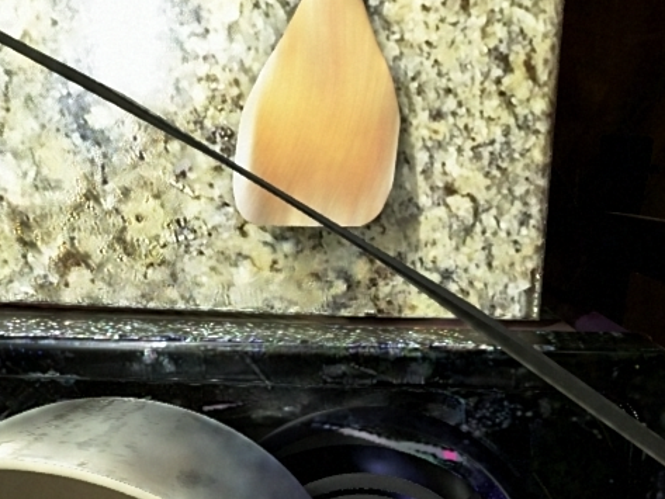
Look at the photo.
The depth gap between pixel [504, 480] and the farther pixel [211, 266] is 0.06 m.
The wooden utensil at pixel [291, 135] sits 0.35 m from the camera.
The depth of pixel [166, 38] is 0.37 m.
The z-distance from the camera to pixel [629, 354] is 0.32 m.
The camera sees pixel [266, 200] at a depth of 0.34 m.
